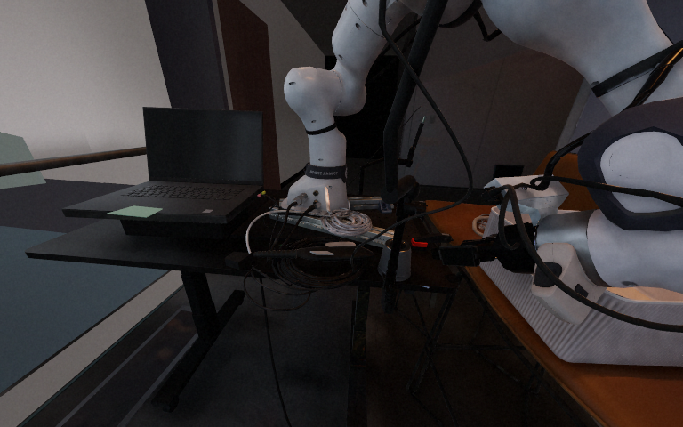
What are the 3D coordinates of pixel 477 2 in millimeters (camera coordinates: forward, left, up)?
(370, -228, 355)

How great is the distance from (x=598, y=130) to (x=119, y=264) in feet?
2.87

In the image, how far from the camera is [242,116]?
2.359 feet

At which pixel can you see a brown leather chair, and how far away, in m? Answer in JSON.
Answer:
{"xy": [662, 388], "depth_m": 0.337}

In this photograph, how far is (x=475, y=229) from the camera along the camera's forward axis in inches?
33.00

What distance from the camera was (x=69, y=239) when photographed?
0.60 meters

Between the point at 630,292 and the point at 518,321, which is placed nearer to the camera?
the point at 518,321

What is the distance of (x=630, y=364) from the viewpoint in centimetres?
36.7

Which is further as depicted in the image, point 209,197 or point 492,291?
point 209,197

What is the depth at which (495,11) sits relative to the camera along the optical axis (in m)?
0.27

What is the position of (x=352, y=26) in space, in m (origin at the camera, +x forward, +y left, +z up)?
(0.443, -0.022, 0.377)

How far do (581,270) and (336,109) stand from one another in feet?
1.88

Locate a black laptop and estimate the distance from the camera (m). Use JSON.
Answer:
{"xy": [197, 188], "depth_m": 0.700}

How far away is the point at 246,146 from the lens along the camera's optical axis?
2.404 ft

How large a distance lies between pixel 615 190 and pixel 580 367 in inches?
14.38

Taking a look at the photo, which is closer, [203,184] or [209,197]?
[209,197]

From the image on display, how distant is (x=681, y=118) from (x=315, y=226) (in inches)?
24.25

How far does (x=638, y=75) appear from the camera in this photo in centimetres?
25.0

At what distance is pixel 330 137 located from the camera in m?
0.60
